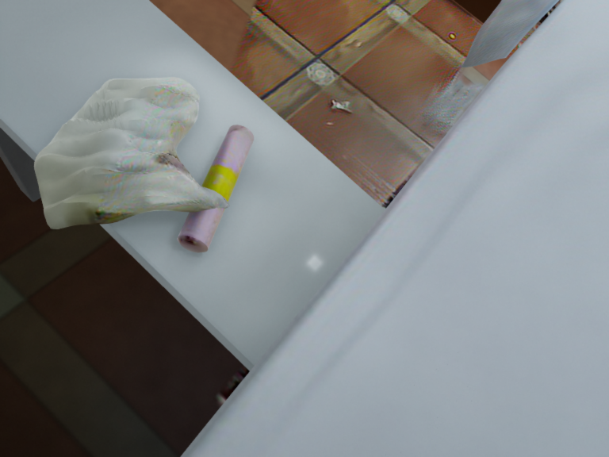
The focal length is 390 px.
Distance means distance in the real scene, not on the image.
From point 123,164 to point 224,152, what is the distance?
0.102m

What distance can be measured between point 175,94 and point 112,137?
9.8 centimetres

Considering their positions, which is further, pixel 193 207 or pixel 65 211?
pixel 193 207

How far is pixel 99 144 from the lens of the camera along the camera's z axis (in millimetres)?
362

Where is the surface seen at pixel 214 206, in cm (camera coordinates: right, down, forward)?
(-8.9, -2.2, 38.3)

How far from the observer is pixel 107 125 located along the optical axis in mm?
378

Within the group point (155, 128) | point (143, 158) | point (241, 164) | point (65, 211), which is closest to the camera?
point (65, 211)

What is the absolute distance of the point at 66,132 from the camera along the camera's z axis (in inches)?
14.55

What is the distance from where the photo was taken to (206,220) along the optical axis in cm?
37.3

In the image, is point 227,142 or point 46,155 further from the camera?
point 227,142

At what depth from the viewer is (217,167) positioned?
0.406 metres

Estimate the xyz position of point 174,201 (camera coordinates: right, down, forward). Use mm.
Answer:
(-118, -24, 354)

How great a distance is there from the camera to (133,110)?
388 millimetres

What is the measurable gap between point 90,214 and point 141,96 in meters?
0.149

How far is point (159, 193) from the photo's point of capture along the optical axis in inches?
13.56

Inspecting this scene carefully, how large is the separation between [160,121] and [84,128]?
7.0 centimetres

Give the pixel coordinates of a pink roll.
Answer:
(235, 153)

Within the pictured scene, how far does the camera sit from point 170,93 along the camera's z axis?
0.421m
